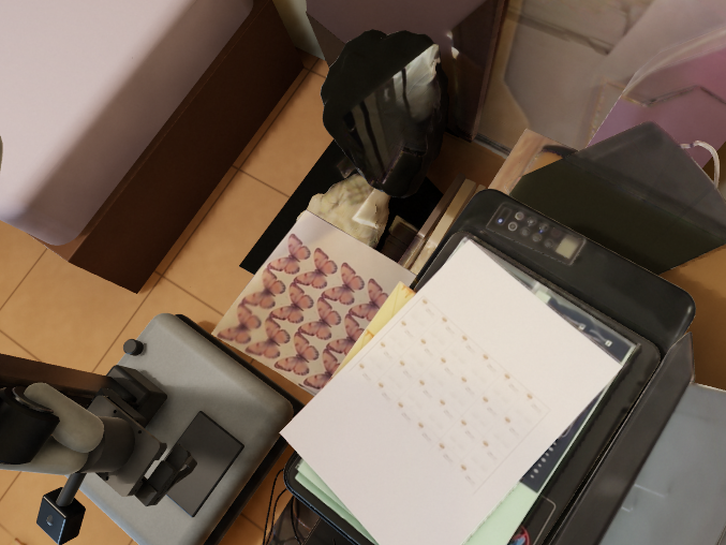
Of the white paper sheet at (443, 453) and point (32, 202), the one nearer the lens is the white paper sheet at (443, 453).
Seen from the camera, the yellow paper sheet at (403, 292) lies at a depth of 619 mm.
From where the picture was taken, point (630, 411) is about 538 mm away.
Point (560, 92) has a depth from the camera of 1295 mm.
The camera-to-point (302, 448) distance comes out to 581 mm.
